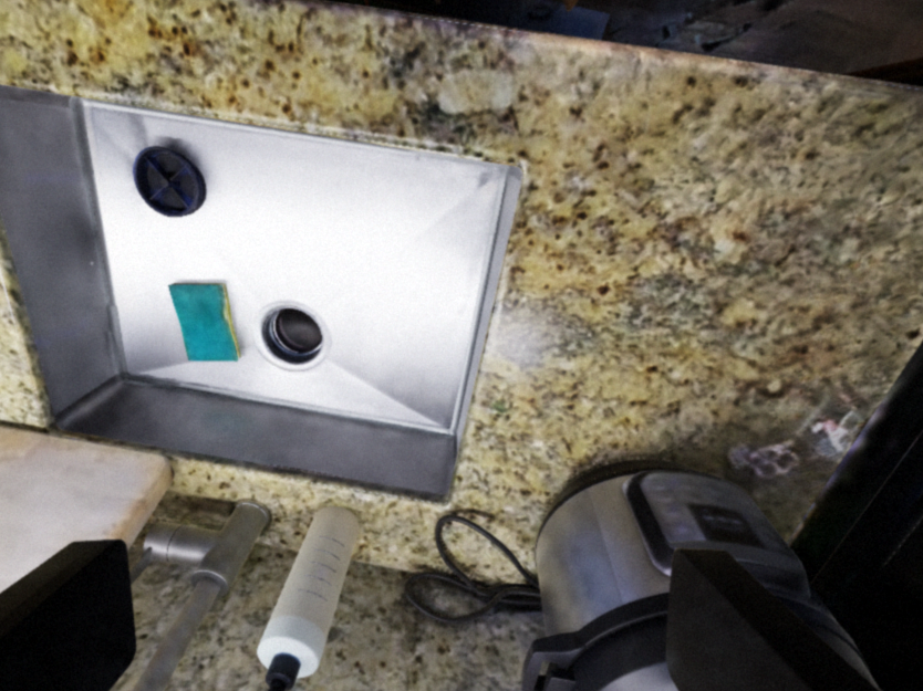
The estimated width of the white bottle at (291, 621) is fifty-nine millimetres.
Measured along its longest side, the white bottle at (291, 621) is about one hundred seventy-three millimetres.
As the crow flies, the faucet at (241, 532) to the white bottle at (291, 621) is one hundred fifty-five millimetres.
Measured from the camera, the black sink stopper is five hundred sixty millimetres away.
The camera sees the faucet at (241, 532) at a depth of five hundred forty-eight millimetres.
